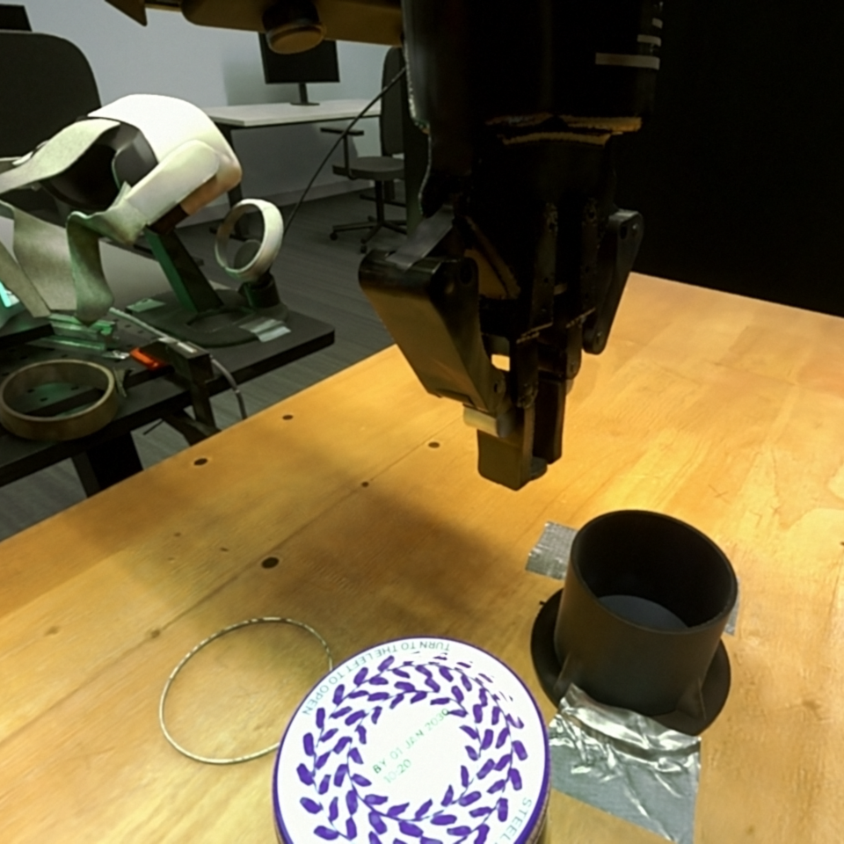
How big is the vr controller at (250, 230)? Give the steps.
True size ≈ 9.0 cm
Opposite edges: (237, 280), (259, 200)
Apparent size = √((259 − 237)² + (280 − 200)²) = 83 px
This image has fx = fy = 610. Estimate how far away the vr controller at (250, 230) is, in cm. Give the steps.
Depth = focal length × true size ÷ apparent size = 610 × 9.0 ÷ 83 = 66.1 cm
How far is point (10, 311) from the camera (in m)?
0.599
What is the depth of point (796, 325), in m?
0.731
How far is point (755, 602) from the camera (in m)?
0.359
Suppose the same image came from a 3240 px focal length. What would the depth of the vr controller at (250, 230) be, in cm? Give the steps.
Depth = focal length × true size ÷ apparent size = 3240 × 9.0 ÷ 83 = 351.3 cm
